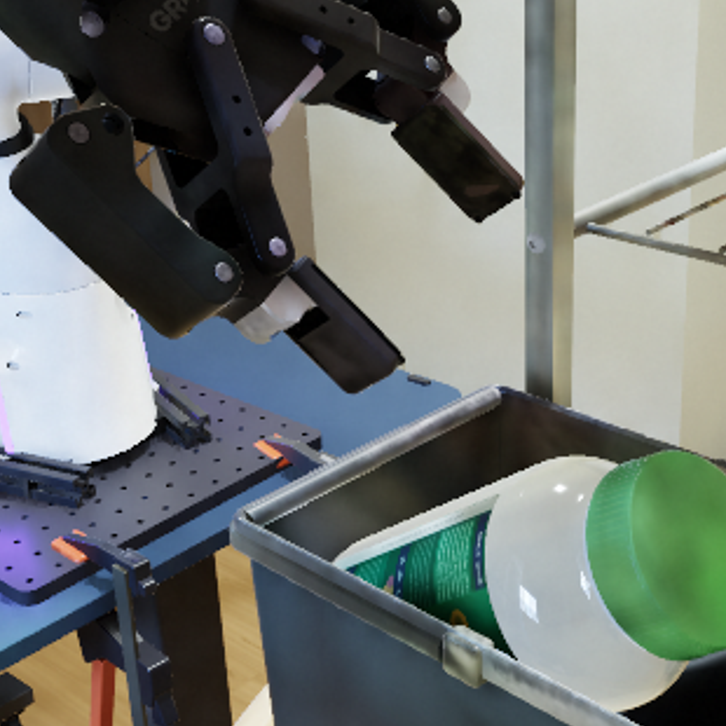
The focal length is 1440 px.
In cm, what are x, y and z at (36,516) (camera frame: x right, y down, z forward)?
(-24.9, 11.7, 108.9)

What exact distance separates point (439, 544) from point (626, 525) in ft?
0.252

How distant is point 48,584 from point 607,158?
147.6cm

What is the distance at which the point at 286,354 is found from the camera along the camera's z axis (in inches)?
54.02

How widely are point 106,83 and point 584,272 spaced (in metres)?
2.066

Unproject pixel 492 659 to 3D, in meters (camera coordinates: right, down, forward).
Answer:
(0.037, 0.085, 0.419)

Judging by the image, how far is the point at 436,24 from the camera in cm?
41.7

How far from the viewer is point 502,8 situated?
90.58 inches

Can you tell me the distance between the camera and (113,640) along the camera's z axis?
1028 mm

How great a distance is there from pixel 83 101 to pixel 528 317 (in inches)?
10.09

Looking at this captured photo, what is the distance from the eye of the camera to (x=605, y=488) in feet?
1.381

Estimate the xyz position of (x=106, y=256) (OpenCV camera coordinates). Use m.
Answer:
(-0.062, -0.026, 0.349)

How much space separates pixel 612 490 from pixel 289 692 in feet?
0.524

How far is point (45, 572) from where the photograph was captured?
3.332ft

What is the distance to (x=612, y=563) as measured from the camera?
407 mm

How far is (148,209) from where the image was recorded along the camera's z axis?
0.339m

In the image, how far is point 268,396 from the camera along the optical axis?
1290 mm
